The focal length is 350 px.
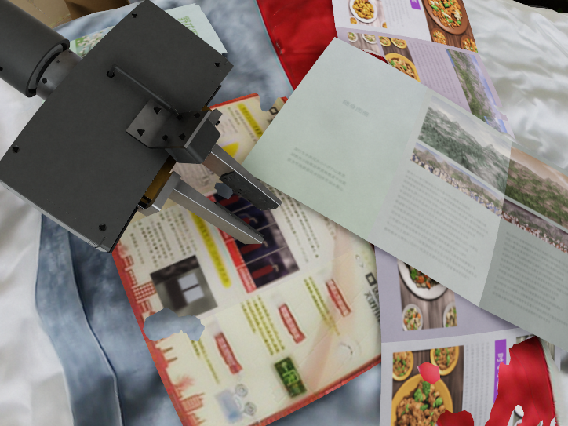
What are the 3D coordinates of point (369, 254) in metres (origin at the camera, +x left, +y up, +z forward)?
(-0.074, -0.035, 0.293)

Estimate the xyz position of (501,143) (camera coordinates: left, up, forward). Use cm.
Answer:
(-26.2, 8.7, 36.0)

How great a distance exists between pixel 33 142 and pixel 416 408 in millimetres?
334

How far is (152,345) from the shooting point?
0.766 ft

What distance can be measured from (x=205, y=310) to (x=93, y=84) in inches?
7.00

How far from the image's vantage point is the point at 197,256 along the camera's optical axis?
26.4cm

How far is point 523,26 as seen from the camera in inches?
19.96

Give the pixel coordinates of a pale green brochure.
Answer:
(522, 203)

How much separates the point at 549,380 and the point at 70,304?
456 millimetres

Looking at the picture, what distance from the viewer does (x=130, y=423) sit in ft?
0.692

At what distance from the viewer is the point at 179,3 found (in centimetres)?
42.0

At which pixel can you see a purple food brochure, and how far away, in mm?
(442,319), 272 mm

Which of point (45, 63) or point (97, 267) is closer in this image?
point (45, 63)

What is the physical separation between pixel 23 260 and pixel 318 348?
0.252 meters

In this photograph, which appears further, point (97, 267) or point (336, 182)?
point (336, 182)

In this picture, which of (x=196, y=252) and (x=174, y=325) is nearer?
(x=174, y=325)

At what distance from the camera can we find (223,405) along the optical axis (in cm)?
22.5

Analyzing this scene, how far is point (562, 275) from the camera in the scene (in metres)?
0.281

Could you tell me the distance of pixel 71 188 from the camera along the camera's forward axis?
0.549ft
